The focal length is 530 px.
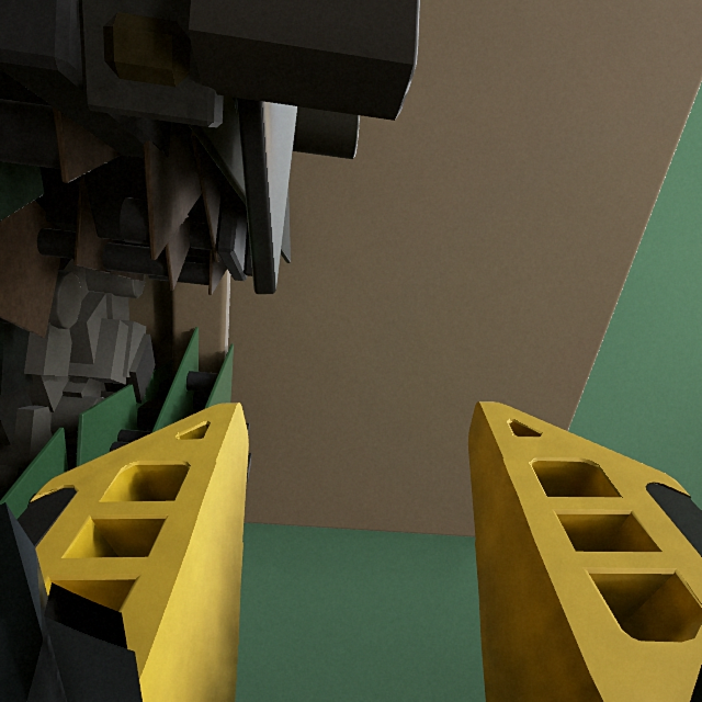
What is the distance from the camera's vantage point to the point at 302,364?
391 mm

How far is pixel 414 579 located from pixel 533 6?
0.483 metres

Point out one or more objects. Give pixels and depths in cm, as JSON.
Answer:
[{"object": "flat grey panel", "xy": [275, 135], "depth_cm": 12.8}]

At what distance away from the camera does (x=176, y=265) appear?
22.1cm

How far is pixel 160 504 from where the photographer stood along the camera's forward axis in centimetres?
7.7

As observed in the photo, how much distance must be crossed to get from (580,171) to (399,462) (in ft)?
0.826

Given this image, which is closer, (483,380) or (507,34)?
(507,34)

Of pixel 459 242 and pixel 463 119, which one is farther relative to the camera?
pixel 459 242

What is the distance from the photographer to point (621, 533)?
0.077 metres

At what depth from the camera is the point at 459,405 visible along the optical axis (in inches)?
16.31

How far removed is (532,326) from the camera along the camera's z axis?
0.387 meters

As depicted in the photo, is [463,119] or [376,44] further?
[463,119]

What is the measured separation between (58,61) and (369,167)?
26.2 centimetres

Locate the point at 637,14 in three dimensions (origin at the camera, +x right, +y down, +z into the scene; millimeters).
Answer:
(163, -191, 301)

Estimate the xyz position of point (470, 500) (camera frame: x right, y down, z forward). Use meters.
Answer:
(0.103, 0.130, 0.460)

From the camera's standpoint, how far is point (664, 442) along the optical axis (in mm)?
467

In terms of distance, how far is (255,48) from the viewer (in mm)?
82

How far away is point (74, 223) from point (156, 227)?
7.9 centimetres
